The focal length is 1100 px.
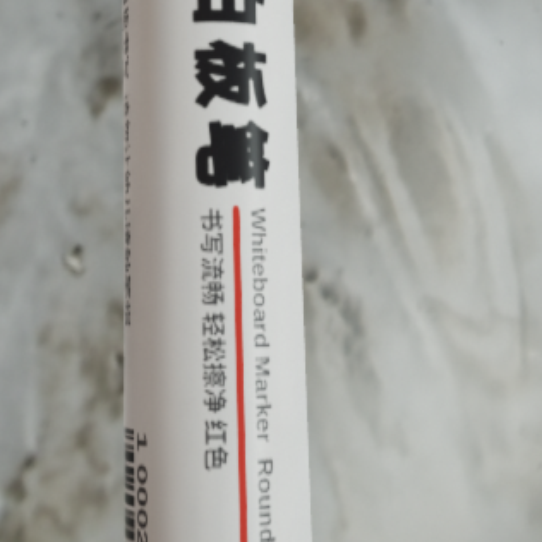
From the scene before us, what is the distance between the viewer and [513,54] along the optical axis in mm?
191

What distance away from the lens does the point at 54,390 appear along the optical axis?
0.160 metres

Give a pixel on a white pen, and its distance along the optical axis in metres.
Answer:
[187,395], 0.089 metres

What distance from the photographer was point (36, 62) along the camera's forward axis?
0.161m

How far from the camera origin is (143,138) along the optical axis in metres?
0.093

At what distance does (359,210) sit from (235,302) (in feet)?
0.300

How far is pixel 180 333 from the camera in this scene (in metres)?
0.090

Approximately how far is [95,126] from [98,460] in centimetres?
4.9

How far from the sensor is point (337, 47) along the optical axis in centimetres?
17.9

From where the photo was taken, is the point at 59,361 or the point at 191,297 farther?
the point at 59,361

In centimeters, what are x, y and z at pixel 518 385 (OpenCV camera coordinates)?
(4.1, 1.9, 18.8)

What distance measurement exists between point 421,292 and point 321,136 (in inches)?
1.20

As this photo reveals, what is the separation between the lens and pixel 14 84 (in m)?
0.160

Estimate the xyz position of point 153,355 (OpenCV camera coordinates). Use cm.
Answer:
(-1.0, 0.7, 9.1)

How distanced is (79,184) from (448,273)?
0.063 m

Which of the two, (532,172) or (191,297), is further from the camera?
(532,172)

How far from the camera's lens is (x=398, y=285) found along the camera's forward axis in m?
0.181
